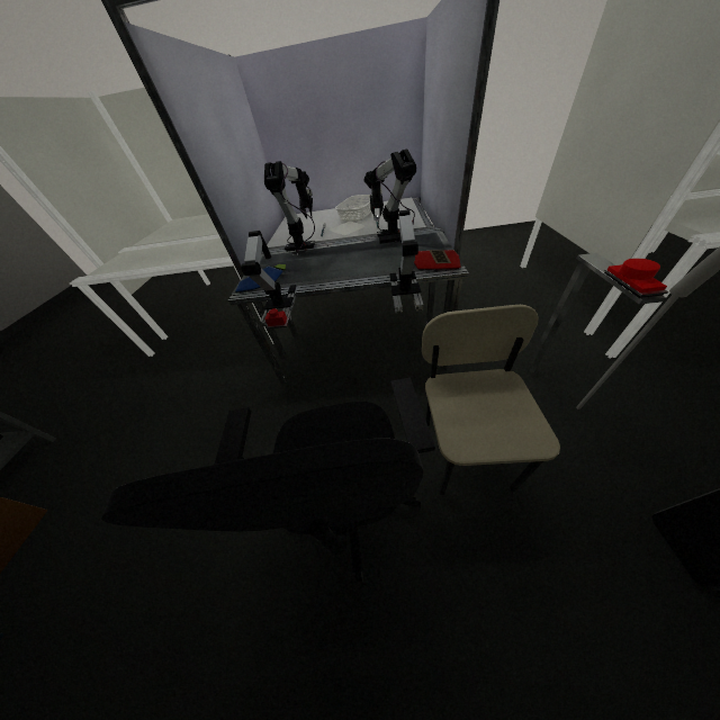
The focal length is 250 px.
Is the white plastic basket seen at [352, 217] or is the red pouch seen at [443, 260] the farther one from the camera? -> white plastic basket
Find the distance between the spot at [249, 218] and the camera. [m] -> 1.63
Which is farther from the spot the photo was taken from, the spot at [298, 443] or the spot at [451, 129]? -> spot at [451, 129]
Tell me how far into the scene the spot at [305, 83] sits, measured from the camera. [m] -> 1.70
